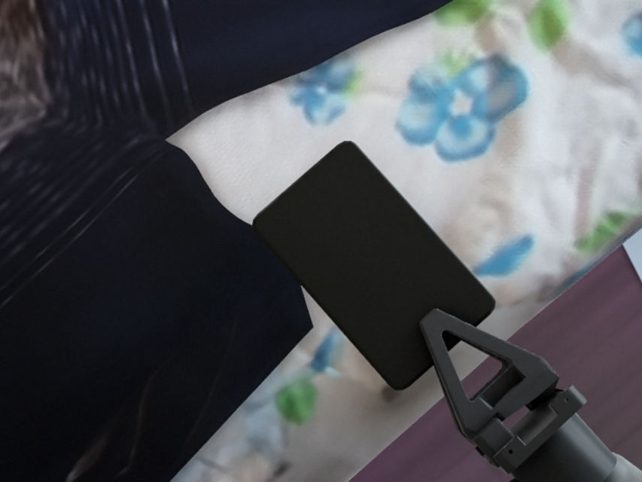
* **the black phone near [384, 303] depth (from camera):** 705 millimetres
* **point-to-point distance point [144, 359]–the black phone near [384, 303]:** 184 millimetres
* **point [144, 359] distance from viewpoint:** 772 millimetres
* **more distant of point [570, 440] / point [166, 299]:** Point [166, 299]
